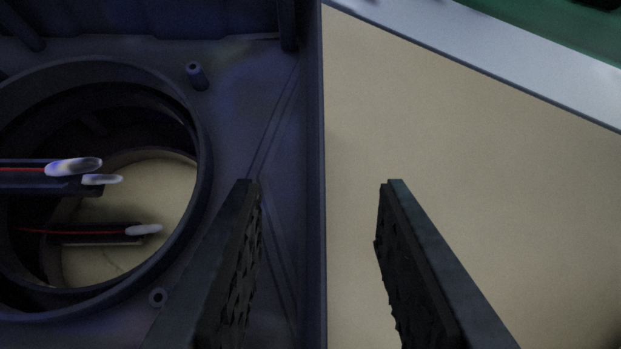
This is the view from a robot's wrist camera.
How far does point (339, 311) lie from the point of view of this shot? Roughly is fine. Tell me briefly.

Approximately 8in.

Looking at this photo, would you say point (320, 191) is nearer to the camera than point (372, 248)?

yes

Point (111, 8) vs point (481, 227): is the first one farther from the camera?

no

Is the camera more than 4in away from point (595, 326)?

yes

